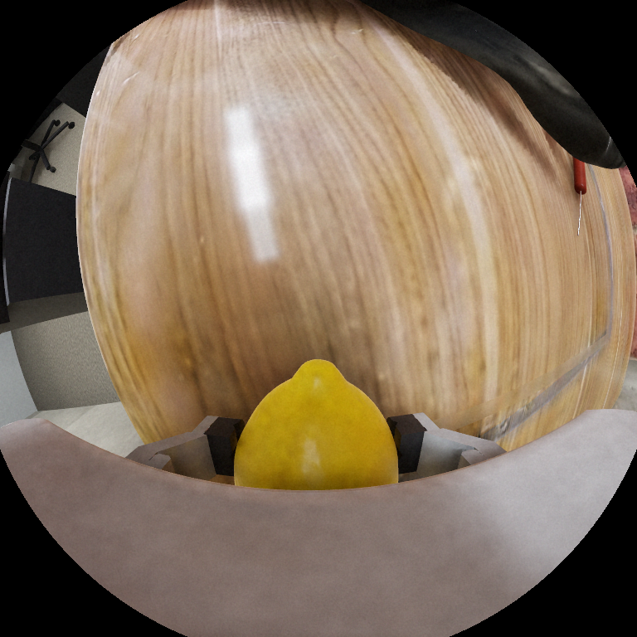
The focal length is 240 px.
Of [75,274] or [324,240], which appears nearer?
[324,240]

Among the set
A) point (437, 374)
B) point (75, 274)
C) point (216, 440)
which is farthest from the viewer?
point (75, 274)

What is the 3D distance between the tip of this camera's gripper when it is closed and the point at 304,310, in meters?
0.051

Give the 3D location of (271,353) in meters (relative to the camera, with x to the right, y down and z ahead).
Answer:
(-0.020, 0.015, 0.102)

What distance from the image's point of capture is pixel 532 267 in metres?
0.106

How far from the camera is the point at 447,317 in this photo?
0.347 ft

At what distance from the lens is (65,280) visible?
0.525 ft

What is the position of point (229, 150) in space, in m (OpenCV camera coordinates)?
(-0.041, -0.077, 0.084)

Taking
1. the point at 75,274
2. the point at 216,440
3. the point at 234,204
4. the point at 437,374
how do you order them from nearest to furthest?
the point at 216,440 < the point at 234,204 < the point at 437,374 < the point at 75,274

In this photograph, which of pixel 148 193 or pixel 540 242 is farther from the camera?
pixel 540 242

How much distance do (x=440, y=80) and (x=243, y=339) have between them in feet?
0.643

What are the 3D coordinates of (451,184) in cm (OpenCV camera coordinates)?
(6.8, -6.8, 9.5)

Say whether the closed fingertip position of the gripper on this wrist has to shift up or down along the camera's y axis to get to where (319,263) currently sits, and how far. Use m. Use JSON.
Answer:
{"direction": "up", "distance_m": 0.069}

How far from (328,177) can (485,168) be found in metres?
0.096

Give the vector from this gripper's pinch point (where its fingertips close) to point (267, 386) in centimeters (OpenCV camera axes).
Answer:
(-2.2, -1.5, 1.8)

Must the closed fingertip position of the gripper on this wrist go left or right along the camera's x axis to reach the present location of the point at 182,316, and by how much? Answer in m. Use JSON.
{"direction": "left", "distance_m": 0.061}

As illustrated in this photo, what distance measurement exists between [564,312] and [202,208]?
25.2 cm

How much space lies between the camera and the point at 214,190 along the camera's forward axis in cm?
8.7

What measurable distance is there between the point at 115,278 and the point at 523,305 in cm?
23.4

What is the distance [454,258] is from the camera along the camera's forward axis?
10.1 centimetres

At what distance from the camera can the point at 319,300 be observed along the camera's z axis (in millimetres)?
99

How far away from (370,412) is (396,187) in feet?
0.311

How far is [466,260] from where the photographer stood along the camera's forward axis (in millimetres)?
102

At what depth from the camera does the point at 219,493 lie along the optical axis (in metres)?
0.032

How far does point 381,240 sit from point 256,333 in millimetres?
67

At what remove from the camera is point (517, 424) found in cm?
12.8
